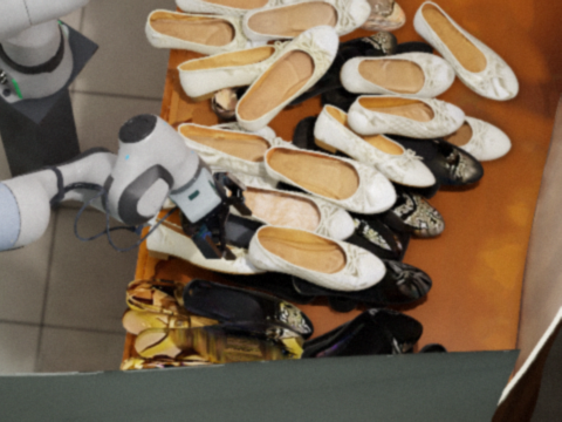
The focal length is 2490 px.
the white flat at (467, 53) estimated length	0.25 meters
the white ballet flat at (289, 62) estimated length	0.25 meters
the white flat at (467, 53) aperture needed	0.07 meters
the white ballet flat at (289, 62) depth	4.59 meters
